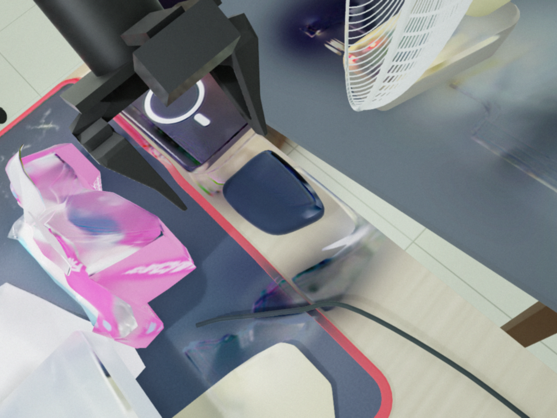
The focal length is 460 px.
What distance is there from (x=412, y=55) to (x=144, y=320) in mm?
295

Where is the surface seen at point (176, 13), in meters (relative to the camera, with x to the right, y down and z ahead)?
(-0.045, -0.085, 0.199)

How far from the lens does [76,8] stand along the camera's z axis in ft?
0.774

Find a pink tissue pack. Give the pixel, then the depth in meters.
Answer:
[115, 233], 0.294 meters

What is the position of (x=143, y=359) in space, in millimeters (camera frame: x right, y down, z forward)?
(-95, 106, 321)

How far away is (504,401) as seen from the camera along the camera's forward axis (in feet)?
0.911

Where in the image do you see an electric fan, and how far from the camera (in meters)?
(374, 69), 0.552 meters

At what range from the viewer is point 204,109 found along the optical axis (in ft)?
1.341

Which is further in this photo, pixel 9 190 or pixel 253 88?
pixel 9 190

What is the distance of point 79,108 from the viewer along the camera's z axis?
0.794ft

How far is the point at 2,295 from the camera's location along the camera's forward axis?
1.172 feet

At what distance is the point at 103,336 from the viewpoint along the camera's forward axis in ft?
1.055

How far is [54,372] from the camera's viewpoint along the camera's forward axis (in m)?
0.280

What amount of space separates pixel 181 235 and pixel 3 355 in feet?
0.500

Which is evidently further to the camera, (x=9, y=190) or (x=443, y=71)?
(x=443, y=71)

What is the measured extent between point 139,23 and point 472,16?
1.547ft

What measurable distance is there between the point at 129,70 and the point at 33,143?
22.6 cm

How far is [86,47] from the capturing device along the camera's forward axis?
0.251 meters

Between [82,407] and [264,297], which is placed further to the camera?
[264,297]
